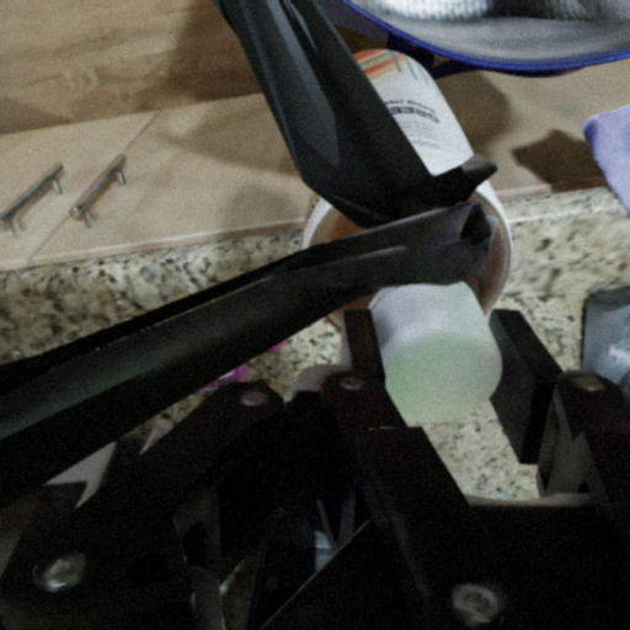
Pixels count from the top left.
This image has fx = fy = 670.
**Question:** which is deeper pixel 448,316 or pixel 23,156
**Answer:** Pixel 23,156

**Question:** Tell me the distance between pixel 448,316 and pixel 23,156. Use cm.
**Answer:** 113.3 centimetres

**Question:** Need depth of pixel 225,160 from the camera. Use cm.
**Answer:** 91.5 centimetres

